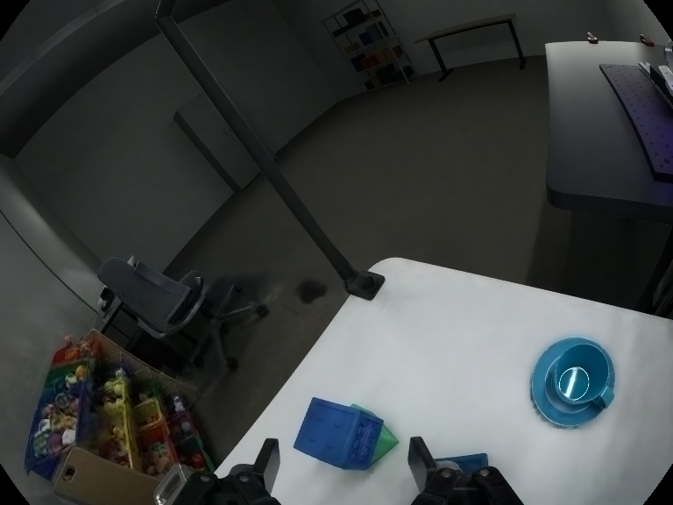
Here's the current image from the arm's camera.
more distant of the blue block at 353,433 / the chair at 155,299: The chair.
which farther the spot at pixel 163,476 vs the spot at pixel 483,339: The spot at pixel 163,476.
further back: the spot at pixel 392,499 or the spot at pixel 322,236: The spot at pixel 322,236.
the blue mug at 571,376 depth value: 19 centimetres.
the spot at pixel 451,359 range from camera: 29 centimetres.
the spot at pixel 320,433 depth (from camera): 20 centimetres.
